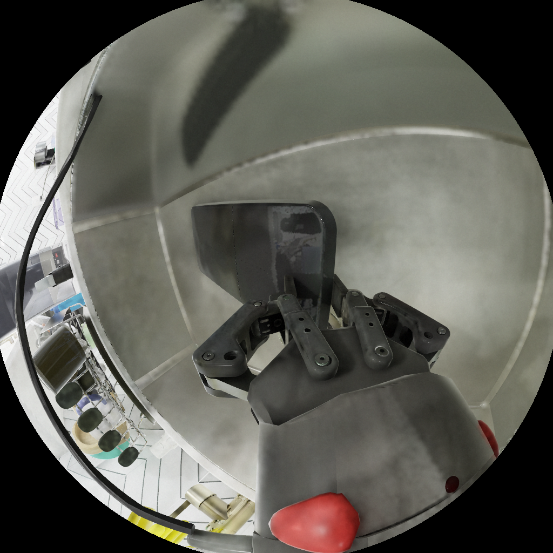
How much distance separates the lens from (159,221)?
0.410 metres

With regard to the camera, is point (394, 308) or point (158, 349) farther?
point (158, 349)

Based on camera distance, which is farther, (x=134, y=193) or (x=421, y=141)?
(x=134, y=193)

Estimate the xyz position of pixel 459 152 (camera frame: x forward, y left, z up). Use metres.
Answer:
(0.110, -0.189, 0.128)

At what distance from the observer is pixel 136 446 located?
0.290m

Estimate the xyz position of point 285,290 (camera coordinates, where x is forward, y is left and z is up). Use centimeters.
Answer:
(13.9, -0.7, -1.0)

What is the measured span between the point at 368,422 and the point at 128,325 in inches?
19.27

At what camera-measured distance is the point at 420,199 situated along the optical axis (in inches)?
6.17

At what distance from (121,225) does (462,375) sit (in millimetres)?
690

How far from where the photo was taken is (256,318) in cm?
10.9

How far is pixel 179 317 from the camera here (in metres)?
0.474

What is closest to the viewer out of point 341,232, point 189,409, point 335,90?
point 335,90

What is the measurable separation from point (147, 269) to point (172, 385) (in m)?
0.279

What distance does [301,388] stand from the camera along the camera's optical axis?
0.208ft

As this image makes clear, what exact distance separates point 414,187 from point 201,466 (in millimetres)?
624

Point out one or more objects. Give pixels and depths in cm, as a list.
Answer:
- black dish rack (108, 361): 23.3 cm
- dark mug (66, 351): 14.6 cm

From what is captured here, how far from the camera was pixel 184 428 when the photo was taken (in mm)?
257

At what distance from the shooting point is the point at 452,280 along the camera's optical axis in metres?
0.163
